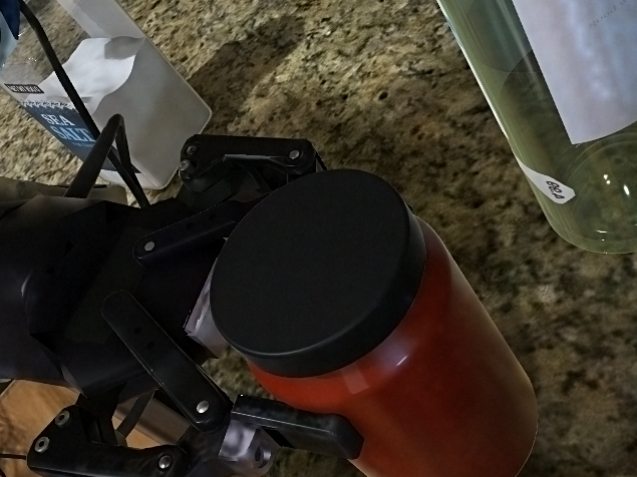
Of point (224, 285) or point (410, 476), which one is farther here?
point (410, 476)

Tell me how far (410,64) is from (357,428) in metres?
0.314

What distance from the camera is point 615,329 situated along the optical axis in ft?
1.097

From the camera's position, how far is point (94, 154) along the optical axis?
360 millimetres

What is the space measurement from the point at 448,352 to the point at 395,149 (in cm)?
24.6

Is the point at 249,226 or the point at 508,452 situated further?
the point at 508,452

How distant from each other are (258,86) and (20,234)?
305 millimetres

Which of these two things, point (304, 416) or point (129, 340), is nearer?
point (304, 416)

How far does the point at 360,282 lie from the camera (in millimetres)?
216

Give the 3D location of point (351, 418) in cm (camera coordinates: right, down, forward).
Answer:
(1.0, 5.3, 23.4)

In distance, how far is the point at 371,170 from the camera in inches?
18.29

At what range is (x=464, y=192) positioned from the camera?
16.51 inches

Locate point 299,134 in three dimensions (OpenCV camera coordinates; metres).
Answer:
(-0.012, -0.067, 0.518)

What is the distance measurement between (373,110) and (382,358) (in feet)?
0.969

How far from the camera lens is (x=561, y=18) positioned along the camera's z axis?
25.3cm

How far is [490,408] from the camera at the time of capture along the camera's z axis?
0.260m

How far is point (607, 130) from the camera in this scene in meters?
0.290

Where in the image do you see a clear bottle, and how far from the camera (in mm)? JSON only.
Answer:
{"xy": [576, 52], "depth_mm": 263}
